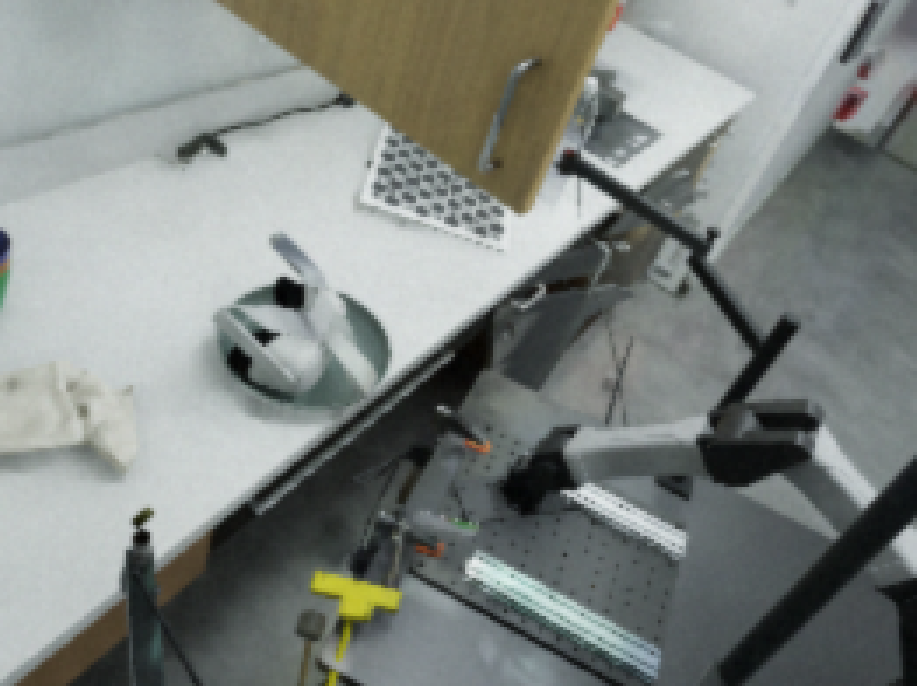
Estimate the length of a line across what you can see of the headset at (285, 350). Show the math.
True size ≈ 17.1 cm
Endpoints: (255, 381), (339, 297)
Size in the image = √((339 - 255)² + (381 - 297)²) = 119 px
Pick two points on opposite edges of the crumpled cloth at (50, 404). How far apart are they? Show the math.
True size ≈ 10.9 cm
Endpoints: (49, 447), (53, 360)
Size in the image = √((53 - 49)² + (447 - 360)²) = 87 px
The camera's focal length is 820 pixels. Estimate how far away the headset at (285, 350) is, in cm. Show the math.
Depth = focal length · true size / size in the image = 820 · 17.1 / 119 = 117.8 cm
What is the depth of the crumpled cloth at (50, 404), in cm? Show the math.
Depth = focal length · true size / size in the image = 820 · 10.9 / 87 = 102.7 cm
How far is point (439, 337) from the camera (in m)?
1.324
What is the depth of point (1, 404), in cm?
96.0
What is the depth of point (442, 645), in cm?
101.4
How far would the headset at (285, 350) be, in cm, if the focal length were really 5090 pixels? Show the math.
Depth = focal length · true size / size in the image = 5090 · 17.1 / 119 = 731.4 cm
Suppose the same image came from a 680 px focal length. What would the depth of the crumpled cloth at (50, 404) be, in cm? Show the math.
Depth = focal length · true size / size in the image = 680 · 10.9 / 87 = 85.2 cm
